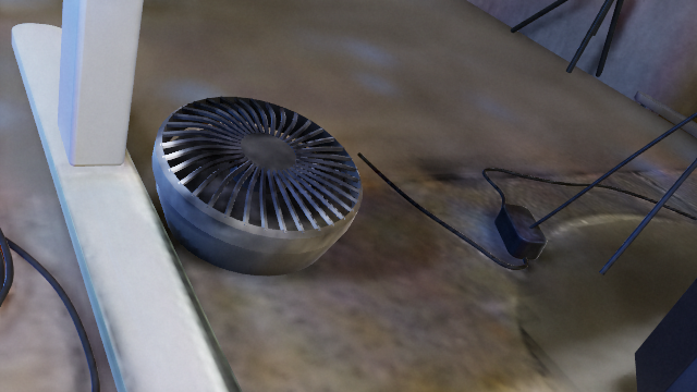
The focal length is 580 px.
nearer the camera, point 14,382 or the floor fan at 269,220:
point 14,382
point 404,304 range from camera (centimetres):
57.2
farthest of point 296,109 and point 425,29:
point 425,29
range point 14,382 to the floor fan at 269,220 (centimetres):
23.0
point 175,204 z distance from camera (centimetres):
50.2
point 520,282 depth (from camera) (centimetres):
66.7
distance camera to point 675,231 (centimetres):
92.6
